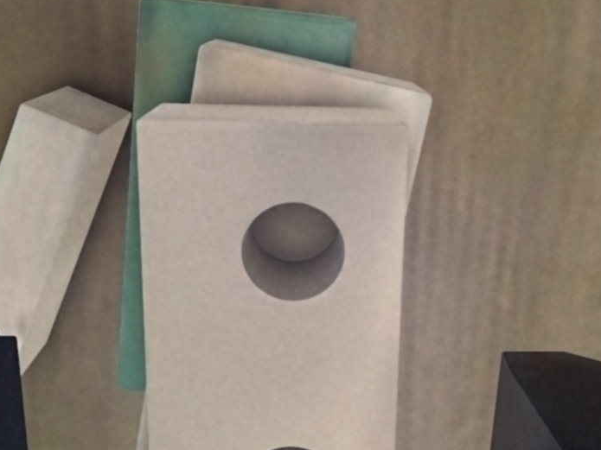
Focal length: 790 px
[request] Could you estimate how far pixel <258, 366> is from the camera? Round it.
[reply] Approximately 9 centimetres.
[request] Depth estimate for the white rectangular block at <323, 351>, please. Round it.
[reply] Approximately 9 centimetres.
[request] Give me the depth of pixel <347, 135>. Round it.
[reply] Approximately 8 centimetres.
